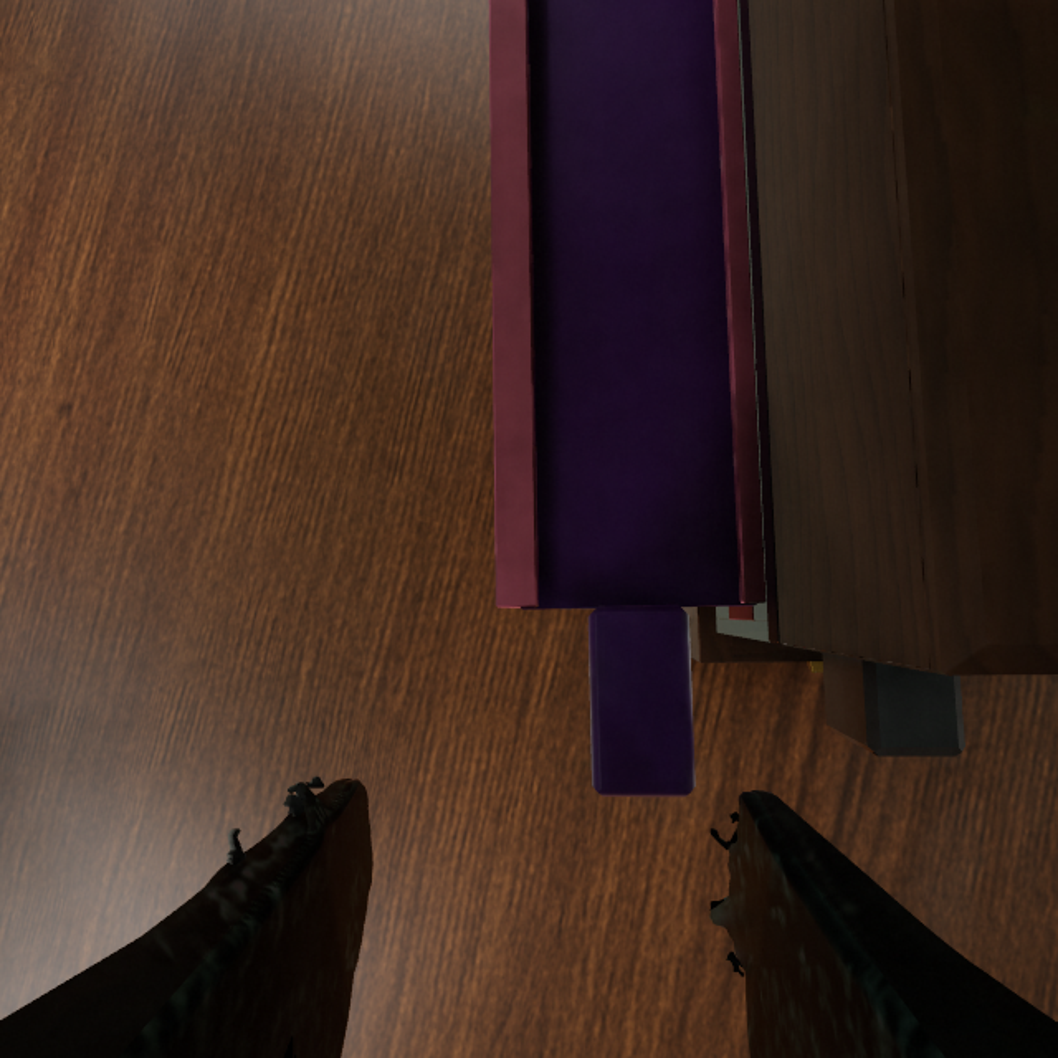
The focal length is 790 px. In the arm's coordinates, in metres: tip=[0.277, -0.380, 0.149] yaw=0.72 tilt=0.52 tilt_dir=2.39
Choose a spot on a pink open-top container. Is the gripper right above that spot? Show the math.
Pink open-top container: pixel (518, 506)
Spot straight below the gripper: (586, 706)
Gap right in the picture ≈ -0.006 m
Gap up in the picture ≈ 0.041 m
Picture right, in the arm's axes = (cos(yaw), sin(yaw)) = (cos(0.72), sin(0.72)) = (0.752, 0.659)
Picture up, in the arm's axes = (-sin(yaw), cos(yaw)) = (-0.659, 0.752)
Move = gap right × picture right + gap up × picture up = -0.006 × (0.752, 0.659) + 0.041 × (-0.659, 0.752) = (-0.032, 0.027) m
New position = tip + move = (0.277, -0.380) + (-0.032, 0.027) = (0.245, -0.353) m
Distance to move = √((-0.032)² + 0.027²) = 0.042 m
Lined up (within 0.02 m)? 0.042 ≥ 0.02, so no
